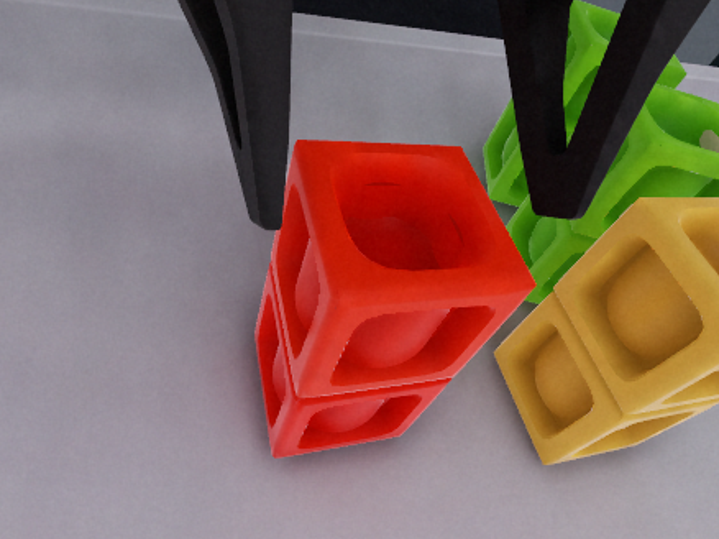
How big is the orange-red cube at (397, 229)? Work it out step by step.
Actual size ≈ 6.0 cm
Endpoints: (385, 143), (419, 382)
Apparent size = √((419 − 385)² + (382 − 143)²) = 241 px
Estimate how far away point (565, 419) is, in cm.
17.3
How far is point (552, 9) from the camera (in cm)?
13.5
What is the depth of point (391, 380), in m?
0.12
